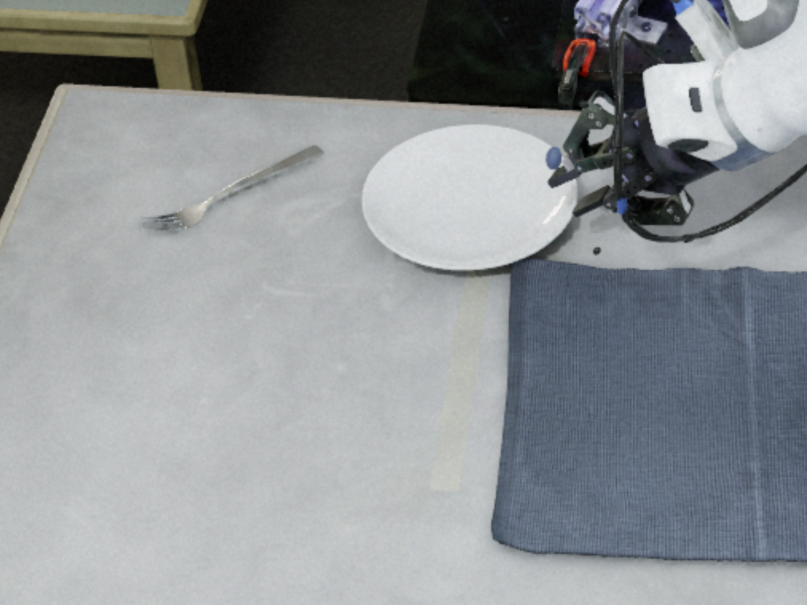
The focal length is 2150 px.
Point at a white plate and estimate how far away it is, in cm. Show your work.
Location: (485, 198)
Edge pixels: (362, 197), (576, 197)
Apparent size = 576 - 362 = 214 px
Physical size: about 19.6 cm
Distance from the camera = focal length * physical size / apparent size = 2150 * 19.6 / 214 = 196.9 cm
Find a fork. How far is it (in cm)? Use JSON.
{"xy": [187, 219], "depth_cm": 198.6}
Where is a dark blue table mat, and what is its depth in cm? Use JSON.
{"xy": [696, 455], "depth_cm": 176.1}
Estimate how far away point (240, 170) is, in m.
2.034
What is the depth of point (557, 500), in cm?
173.2
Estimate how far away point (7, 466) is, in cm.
178.5
